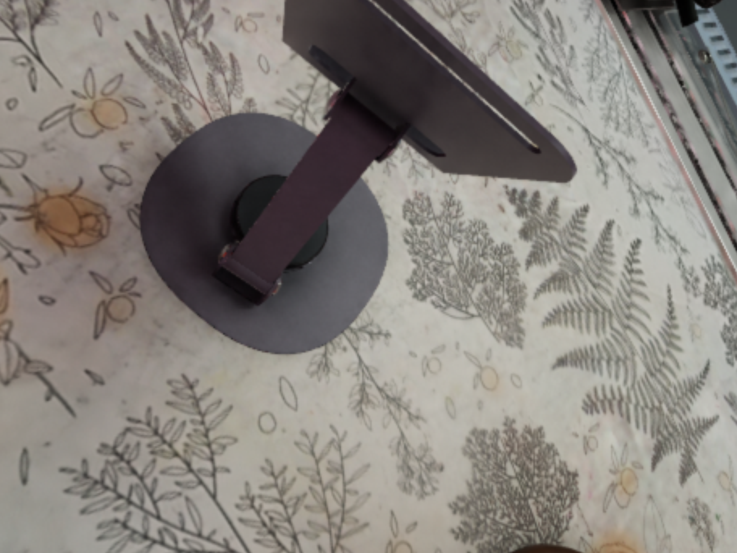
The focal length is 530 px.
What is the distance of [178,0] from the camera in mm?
194

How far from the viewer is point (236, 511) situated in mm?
153

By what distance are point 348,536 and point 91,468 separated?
3.09 inches

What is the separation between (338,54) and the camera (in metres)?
0.116

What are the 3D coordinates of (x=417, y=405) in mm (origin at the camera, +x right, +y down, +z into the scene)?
(18, 46, 191)

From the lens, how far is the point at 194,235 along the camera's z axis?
17.0 cm

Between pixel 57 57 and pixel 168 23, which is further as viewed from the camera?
pixel 168 23

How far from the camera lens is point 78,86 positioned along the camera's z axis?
0.168 m

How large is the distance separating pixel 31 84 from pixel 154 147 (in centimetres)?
3.8

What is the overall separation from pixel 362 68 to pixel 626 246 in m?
0.211

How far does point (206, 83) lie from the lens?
7.45 inches

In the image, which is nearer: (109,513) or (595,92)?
(109,513)

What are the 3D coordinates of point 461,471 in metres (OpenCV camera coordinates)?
(0.033, 0.070, 0.192)

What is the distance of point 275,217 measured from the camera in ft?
0.491

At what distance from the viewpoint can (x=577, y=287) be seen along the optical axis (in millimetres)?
249

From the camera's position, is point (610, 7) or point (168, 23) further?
point (610, 7)

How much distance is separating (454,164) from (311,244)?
0.205 ft
